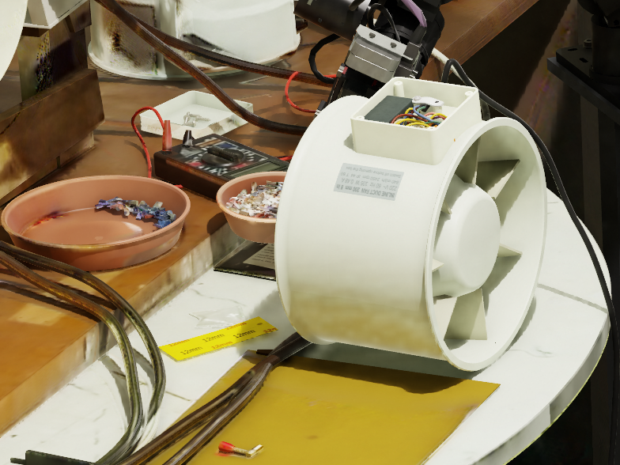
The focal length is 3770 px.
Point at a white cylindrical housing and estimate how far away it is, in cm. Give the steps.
Pixel: (446, 234)
Opposite edges: (389, 351), (437, 82)
Size in the image = √((437 − 389)² + (351 − 82)²) = 273 px
True size ≈ 22.4 cm
Distance from the camera = focal length × true size / size in the image = 3770 × 22.4 / 273 = 309.3 cm
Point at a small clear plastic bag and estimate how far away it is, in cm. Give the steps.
Pixel: (230, 312)
Opposite edges: (199, 320), (244, 314)
Size in the image = √((244 − 199)² + (320 − 314)²) = 45 px
True size ≈ 3.9 cm
Distance from the camera = focal length × true size / size in the image = 3770 × 3.9 / 45 = 326.7 cm
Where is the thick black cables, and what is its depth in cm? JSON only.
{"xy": [168, 435], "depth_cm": 299.8}
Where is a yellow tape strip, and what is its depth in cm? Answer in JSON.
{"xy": [253, 330], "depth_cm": 320.8}
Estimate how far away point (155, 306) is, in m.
3.25
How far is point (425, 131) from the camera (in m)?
3.02
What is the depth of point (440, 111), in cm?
308.1
